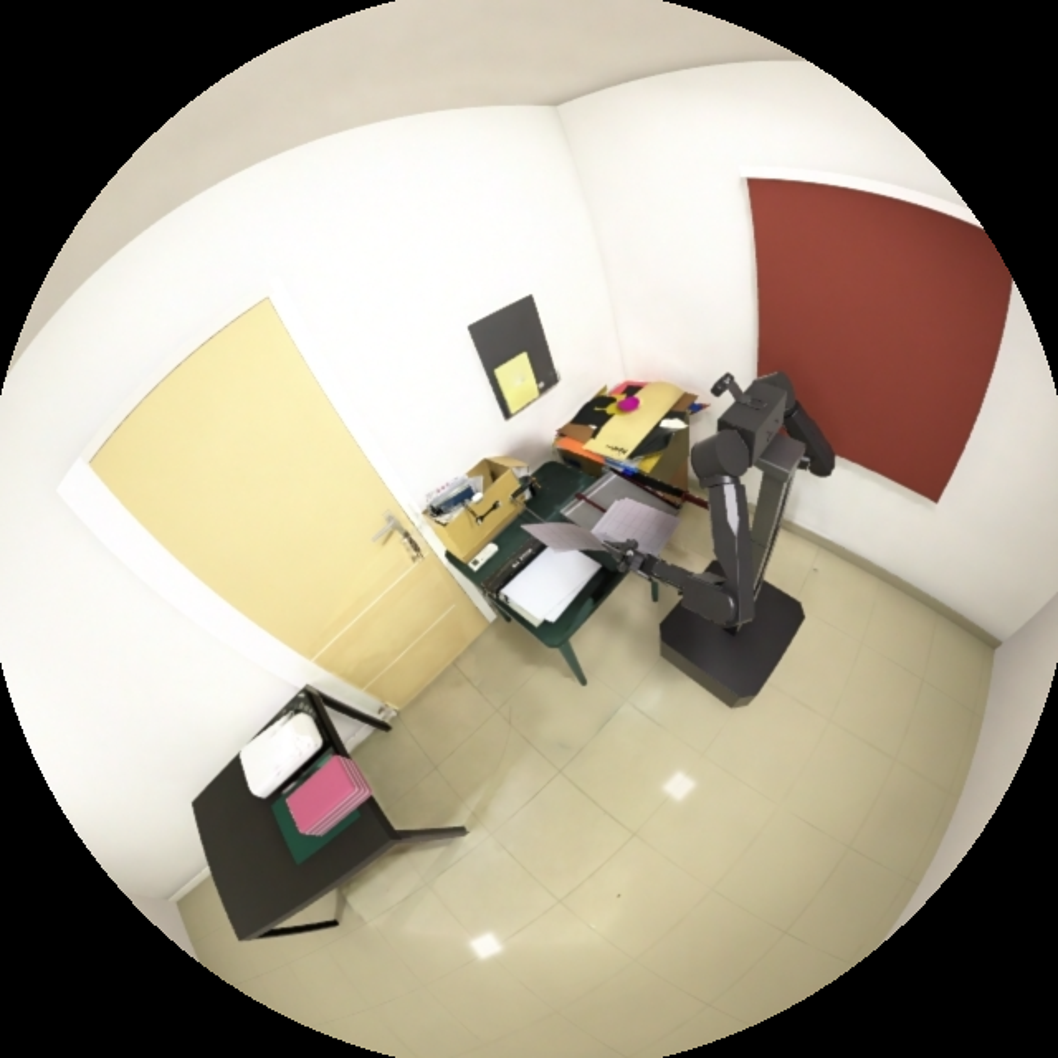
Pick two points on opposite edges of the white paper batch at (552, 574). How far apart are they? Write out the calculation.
True size ≈ 31.1 cm
Endpoints: (519, 605), (577, 553)
Size in pixels = √((577 - 519)² + (605 - 553)²) = 78 px
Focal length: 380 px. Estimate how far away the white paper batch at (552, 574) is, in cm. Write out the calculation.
Distance from the camera = focal length × true size / size in pixels = 380 × 31.1 / 78 = 151.5 cm
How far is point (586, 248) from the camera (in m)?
1.62
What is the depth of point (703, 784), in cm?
135.2
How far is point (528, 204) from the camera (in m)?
1.29
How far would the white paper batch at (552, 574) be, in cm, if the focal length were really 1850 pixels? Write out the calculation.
Distance from the camera = focal length × true size / size in pixels = 1850 × 31.1 / 78 = 737.6 cm
